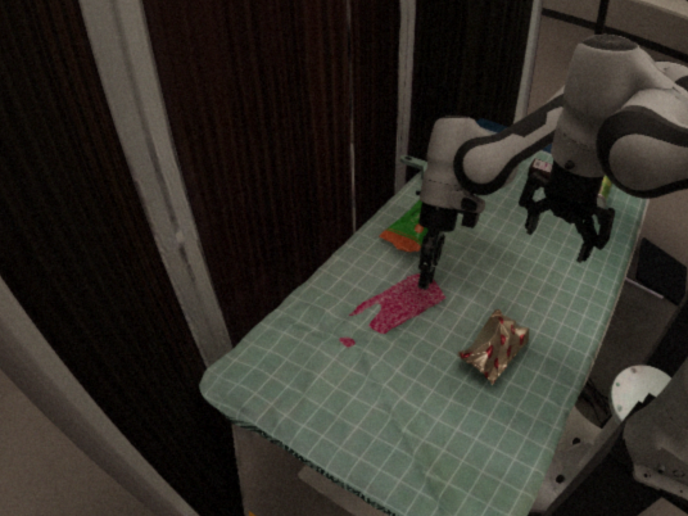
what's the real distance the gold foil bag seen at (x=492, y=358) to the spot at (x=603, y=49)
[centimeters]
Approx. 59.7 centimeters

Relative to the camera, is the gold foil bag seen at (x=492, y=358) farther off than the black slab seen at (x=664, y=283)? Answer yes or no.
No

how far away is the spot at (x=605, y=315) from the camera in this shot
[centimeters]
Approx. 103.3 centimeters

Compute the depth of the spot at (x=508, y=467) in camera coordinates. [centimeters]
Approx. 81.1 centimeters

